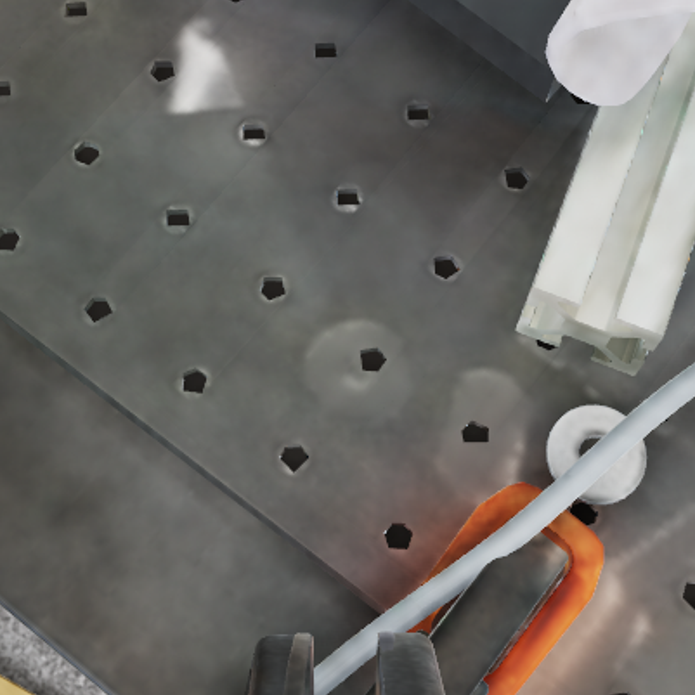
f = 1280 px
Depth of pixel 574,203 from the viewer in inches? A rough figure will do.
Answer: 9 inches
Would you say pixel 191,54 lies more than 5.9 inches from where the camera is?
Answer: yes
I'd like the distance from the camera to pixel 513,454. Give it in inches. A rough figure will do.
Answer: 10 inches
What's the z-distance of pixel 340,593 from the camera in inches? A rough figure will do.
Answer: 10 inches
